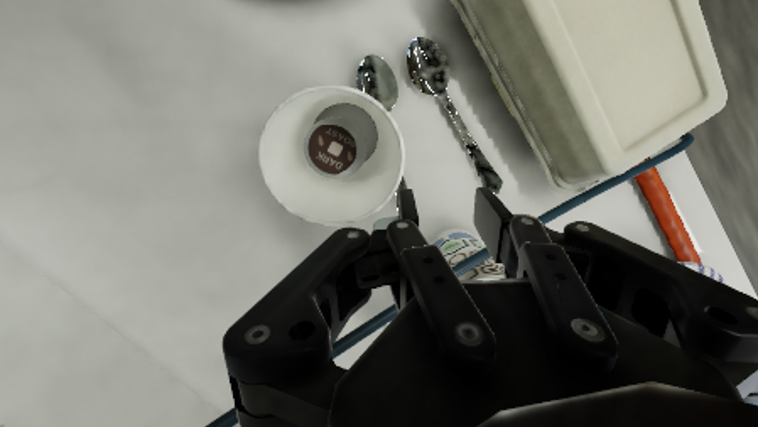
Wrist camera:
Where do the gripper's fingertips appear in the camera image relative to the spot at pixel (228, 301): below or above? The gripper's fingertips appear above the spot at pixel (228, 301) in the camera image.
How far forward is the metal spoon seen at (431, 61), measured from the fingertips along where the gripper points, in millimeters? 155 millimeters along the approach axis.
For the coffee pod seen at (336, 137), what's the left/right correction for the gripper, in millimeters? About 68 millimeters left.
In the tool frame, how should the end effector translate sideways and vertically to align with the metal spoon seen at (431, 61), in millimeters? Move the gripper 14 millimeters right and 72 millimeters up.
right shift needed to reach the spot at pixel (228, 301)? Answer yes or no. no
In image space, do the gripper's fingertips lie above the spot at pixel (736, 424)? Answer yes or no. Yes.
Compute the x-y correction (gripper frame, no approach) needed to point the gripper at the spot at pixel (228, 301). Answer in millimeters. Aligning the claw with the spot at pixel (228, 301) in the tool frame takes 198 millimeters left and 170 millimeters down.
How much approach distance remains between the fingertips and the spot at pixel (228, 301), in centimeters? 13.5 centimeters more.
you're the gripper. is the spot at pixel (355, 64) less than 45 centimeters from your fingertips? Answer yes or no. yes
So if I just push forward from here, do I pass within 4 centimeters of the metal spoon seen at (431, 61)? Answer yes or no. no
